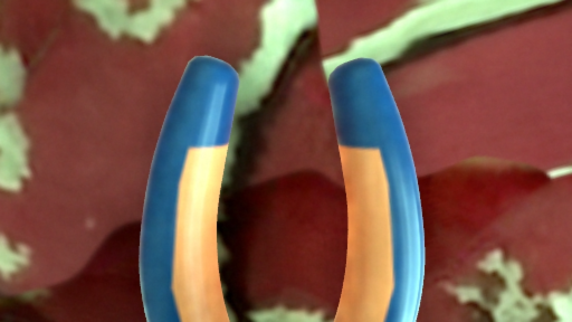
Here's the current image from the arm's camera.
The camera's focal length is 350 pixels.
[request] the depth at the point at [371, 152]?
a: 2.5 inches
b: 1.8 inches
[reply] a: 2.5 inches
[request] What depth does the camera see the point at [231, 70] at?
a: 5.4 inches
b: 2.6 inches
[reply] b: 2.6 inches
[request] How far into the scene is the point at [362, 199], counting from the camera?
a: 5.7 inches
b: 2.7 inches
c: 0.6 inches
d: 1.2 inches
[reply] b: 2.7 inches
